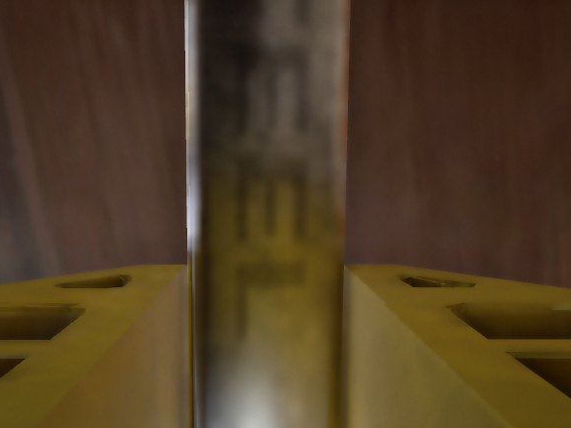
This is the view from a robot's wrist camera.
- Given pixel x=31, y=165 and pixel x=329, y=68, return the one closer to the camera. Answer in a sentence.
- Pixel x=329, y=68 is closer to the camera.
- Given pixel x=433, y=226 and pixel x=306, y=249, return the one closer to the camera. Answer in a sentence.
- Pixel x=306, y=249 is closer to the camera.
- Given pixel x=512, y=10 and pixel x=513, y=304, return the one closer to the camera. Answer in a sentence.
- Pixel x=513, y=304 is closer to the camera.
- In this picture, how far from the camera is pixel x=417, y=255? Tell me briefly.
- About 115 millimeters from the camera.
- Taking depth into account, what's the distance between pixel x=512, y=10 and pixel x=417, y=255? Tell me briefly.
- 38 millimeters or so.
